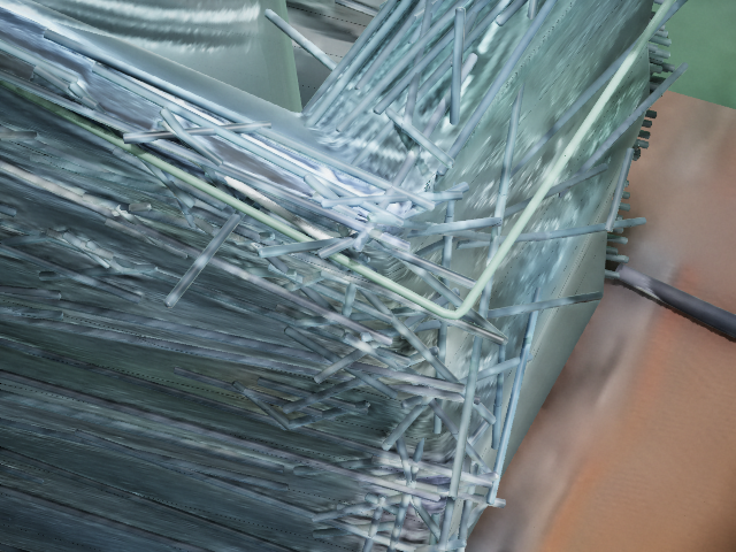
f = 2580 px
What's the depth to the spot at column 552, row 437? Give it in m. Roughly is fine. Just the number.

0.71

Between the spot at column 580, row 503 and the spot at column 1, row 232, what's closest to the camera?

spot at column 1, row 232

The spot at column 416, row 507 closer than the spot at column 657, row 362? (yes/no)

Yes

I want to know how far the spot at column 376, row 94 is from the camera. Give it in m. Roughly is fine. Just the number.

0.53

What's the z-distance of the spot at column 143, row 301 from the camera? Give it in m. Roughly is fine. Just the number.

0.57

